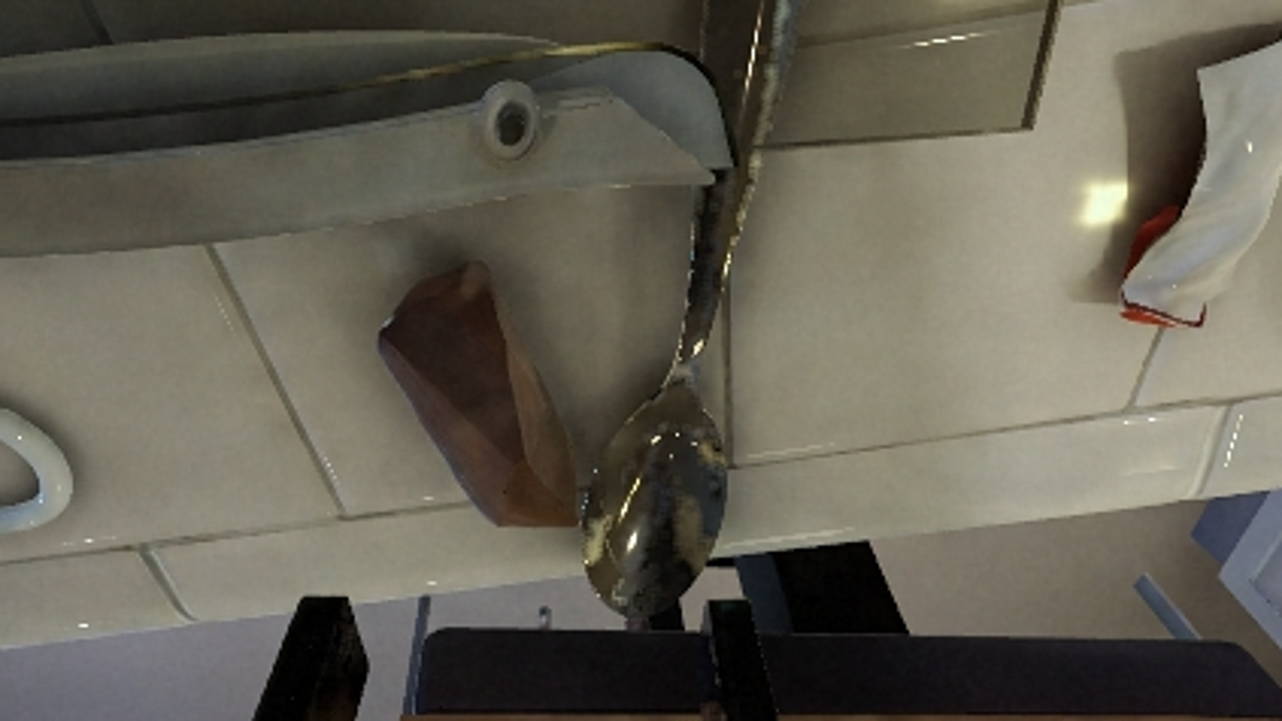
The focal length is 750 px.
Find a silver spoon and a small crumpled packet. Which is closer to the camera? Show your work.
Silver spoon: pixel (677, 443), depth: about 20.2 cm
Small crumpled packet: pixel (1183, 265), depth: about 17.0 cm
Depths: 17.0 < 20.2
Answer: small crumpled packet
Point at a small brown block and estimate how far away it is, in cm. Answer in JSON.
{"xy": [444, 343], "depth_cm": 14.9}
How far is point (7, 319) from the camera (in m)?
0.169
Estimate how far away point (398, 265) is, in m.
0.166
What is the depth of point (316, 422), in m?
0.193
